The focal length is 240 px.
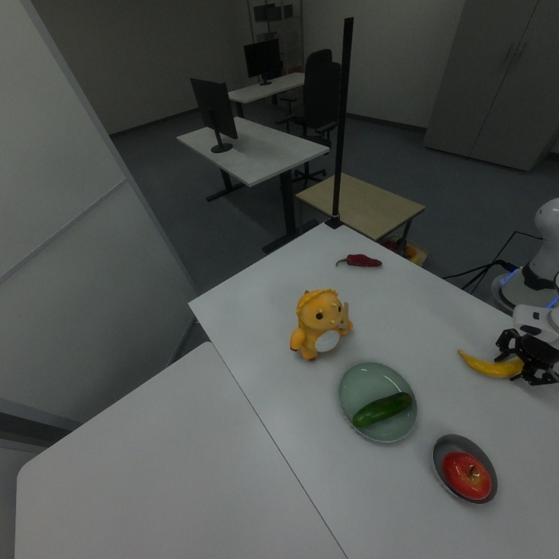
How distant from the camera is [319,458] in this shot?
596mm

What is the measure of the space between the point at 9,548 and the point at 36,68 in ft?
4.458

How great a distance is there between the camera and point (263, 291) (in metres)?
0.969

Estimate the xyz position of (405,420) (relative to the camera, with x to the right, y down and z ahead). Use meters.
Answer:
(0.322, 0.358, 0.621)

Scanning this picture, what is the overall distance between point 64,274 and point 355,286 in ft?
3.587

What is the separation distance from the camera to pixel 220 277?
6.964ft

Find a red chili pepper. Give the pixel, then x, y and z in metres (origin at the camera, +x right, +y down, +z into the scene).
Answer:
(360, 260), at (0.327, -0.078, 0.975)

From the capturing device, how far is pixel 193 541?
0.529 m

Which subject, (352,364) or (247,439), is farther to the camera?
(352,364)

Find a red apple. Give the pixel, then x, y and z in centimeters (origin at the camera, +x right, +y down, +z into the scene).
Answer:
[463,472], at (37.3, 39.0, 49.5)

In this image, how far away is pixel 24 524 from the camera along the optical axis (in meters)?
0.583

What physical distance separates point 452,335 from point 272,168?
1.535 metres

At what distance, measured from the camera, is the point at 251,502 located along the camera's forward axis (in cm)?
55.8

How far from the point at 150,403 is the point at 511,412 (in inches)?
38.62

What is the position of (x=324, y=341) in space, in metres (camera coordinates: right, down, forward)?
(0.129, 0.175, 0.688)

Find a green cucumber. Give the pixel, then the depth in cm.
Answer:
[391, 409], 60.7 cm

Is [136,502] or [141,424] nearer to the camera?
[136,502]

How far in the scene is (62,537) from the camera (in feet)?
1.836

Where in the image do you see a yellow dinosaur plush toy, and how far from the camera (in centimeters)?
(313, 323), 63.5 centimeters

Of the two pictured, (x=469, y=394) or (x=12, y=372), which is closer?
(x=469, y=394)

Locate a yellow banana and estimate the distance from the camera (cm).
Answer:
(502, 368), 64.9 cm

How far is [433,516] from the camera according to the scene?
509 mm
